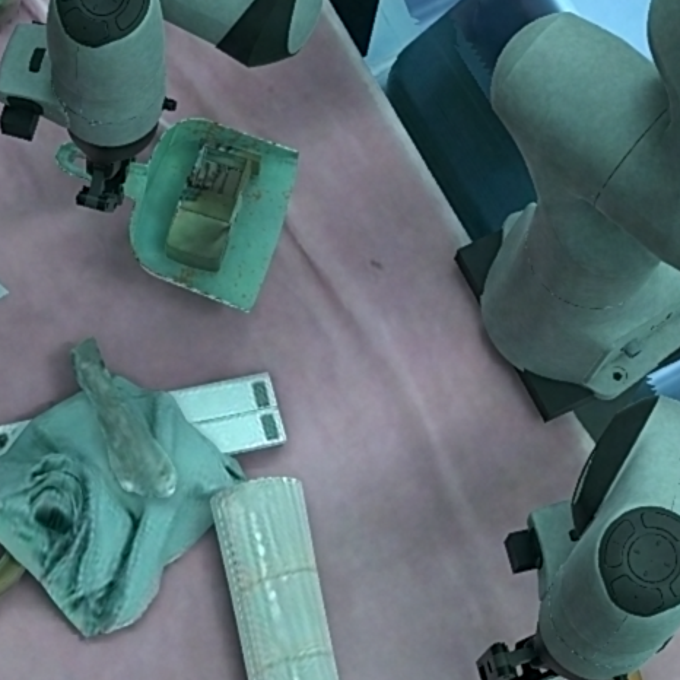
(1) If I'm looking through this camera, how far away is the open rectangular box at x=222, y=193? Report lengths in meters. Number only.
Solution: 2.06
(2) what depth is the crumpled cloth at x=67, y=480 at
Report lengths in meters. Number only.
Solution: 1.99
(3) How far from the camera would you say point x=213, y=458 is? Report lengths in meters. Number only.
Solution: 2.04
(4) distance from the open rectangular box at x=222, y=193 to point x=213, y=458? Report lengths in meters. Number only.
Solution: 0.23
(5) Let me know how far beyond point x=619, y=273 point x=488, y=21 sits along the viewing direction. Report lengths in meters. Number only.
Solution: 0.42
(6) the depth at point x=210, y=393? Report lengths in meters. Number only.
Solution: 2.07
